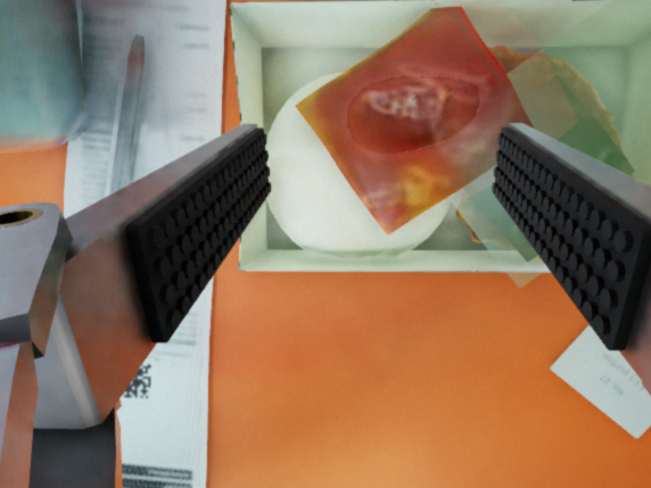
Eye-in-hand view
<question>Checking: how far is the pen @ (120, 160) from my camera right now in centimetres? Return JSON.</question>
<answer>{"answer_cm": 22.2}</answer>
<question>Checking: how far is pixel (82, 107) from my camera right now in centimetres? Return JSON.</question>
<answer>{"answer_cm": 22.0}</answer>
<question>Checking: how far is the red sauce sachet @ (415, 123) from my camera right now in centimetres? Return JSON.</question>
<answer>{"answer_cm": 16.7}</answer>
<question>Checking: how far is pixel (133, 75) from my camera right now in centimetres? Return JSON.</question>
<answer>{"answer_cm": 21.5}</answer>
<question>Checking: how far is pixel (492, 444) from my camera right now in centimetres? Return JSON.</question>
<answer>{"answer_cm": 23.6}</answer>
<question>Checking: how far is pixel (207, 90) from my camera right now in centimetres? Return JSON.</question>
<answer>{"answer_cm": 21.9}</answer>
<question>Where along the depth axis is pixel (345, 302), counting from the camera in centimetres? Return JSON.</question>
<answer>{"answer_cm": 23.2}</answer>
<question>Looking at this photo, what's the depth of pixel (191, 378) in centimetres? Return JSON.</question>
<answer>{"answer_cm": 24.5}</answer>
